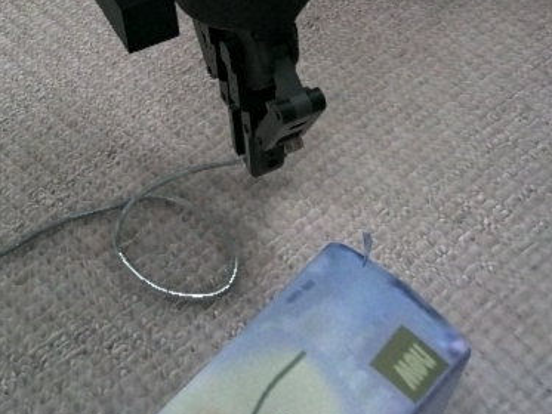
Q: Tell me the distance from the viewpoint to the surface at (219, 40).
a. 143.5 cm
b. 57.9 cm
c. 225.9 cm
d. 91.1 cm
A: b
Q: Tell me the distance from the viewpoint to the surface at (179, 175).
a. 14.4 cm
b. 30.0 cm
c. 62.6 cm
A: c
Q: Tell me the distance from the viewpoint to the surface at (239, 410).
a. 75.3 cm
b. 43.0 cm
c. 131.8 cm
A: b
Q: Tell me the distance from the viewpoint to the surface at (392, 294).
a. 47.5 cm
b. 23.9 cm
A: a
Q: Tell me the distance from the viewpoint to the surface at (261, 42).
a. 53.2 cm
b. 33.8 cm
A: a
Q: Tell me the distance from the viewpoint to the surface at (253, 358).
a. 82.9 cm
b. 24.2 cm
c. 44.8 cm
A: c
Q: Is the surface at (367, 294) in excess of 30 cm from the lens?
a. No
b. Yes
A: b
